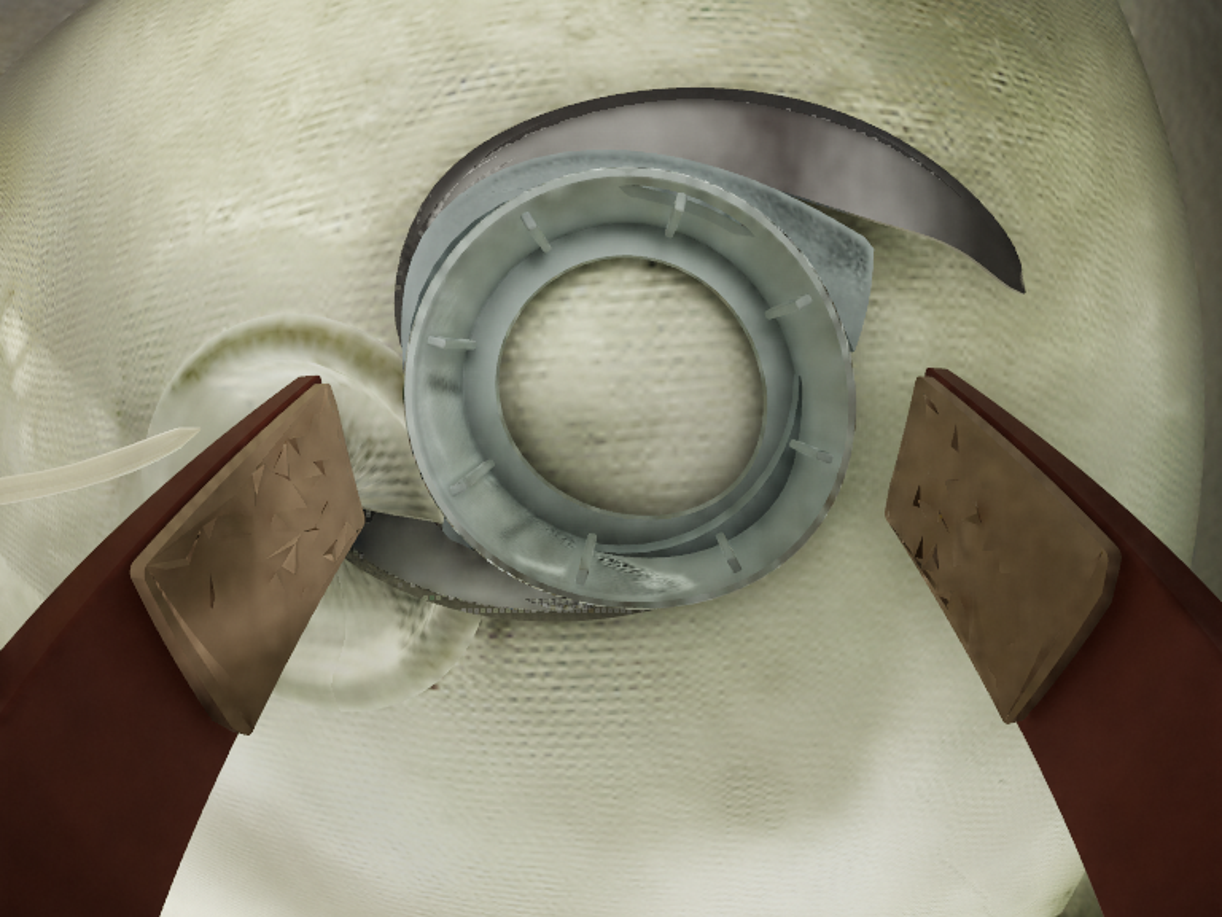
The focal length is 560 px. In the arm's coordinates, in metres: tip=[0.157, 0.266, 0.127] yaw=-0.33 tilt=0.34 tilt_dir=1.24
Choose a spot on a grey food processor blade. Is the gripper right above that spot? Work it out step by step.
Grey food processor blade: at (551, 175)
Going straight down, the gripper lands at: (623, 426)
Gap right in the picture ≈ -0.010 m
Gap up in the picture ≈ 0.038 m
Picture right, in the arm's axes = (cos(yaw), sin(yaw)) = (cos(-0.33), sin(-0.33)) = (0.946, -0.324)
Picture up, in the arm's axes = (-sin(yaw), cos(yaw)) = (0.324, 0.946)
Move = gap right × picture right + gap up × picture up = -0.010 × (0.946, -0.324) + 0.038 × (0.324, 0.946) = (0.003, 0.039) m
Goal = tip + move = (0.157, 0.266) + (0.003, 0.039) = (0.160, 0.305) m
Length of the move = √(0.003² + 0.039²) = 0.039 m
Lined up (within 0.02 m)? 0.039 ≥ 0.02, so no
